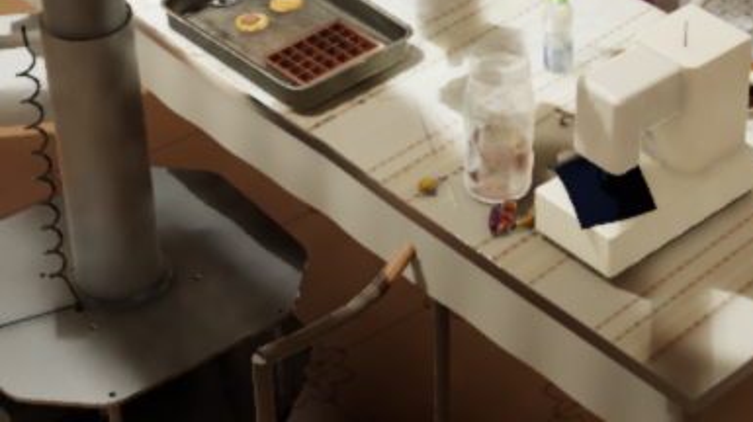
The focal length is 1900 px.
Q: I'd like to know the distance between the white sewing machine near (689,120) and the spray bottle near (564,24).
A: 0.46 m
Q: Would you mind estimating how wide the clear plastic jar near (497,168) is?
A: 0.11 m
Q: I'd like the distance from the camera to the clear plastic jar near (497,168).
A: 3.06 m
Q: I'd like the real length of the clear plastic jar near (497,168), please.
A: 0.27 m
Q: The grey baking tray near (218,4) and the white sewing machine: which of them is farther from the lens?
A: the grey baking tray
